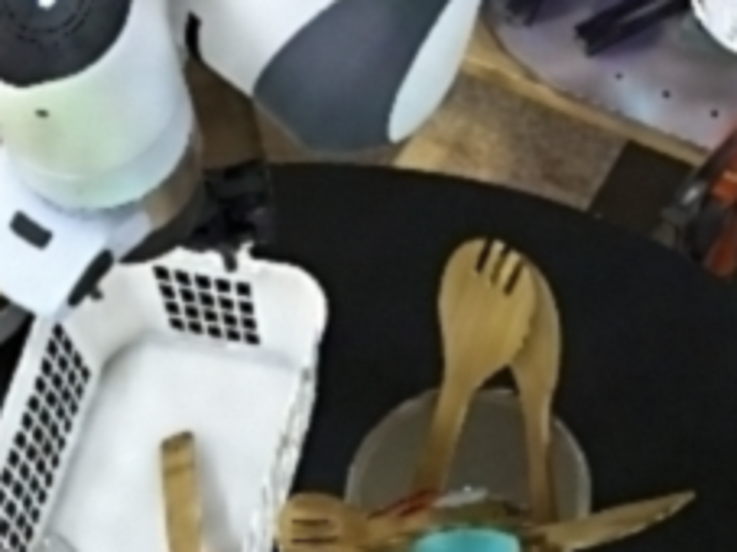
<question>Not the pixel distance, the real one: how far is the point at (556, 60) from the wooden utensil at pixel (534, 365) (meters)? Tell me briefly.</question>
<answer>roughly 0.46 meters</answer>
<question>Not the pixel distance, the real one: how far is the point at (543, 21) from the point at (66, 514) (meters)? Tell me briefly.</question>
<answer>roughly 0.55 meters</answer>
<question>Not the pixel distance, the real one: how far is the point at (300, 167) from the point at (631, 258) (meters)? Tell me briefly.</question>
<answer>roughly 0.26 meters</answer>
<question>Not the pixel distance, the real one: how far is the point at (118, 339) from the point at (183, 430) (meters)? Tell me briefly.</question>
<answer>roughly 0.09 meters</answer>
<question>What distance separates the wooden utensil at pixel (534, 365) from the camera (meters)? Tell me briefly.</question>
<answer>About 1.15 meters from the camera.</answer>
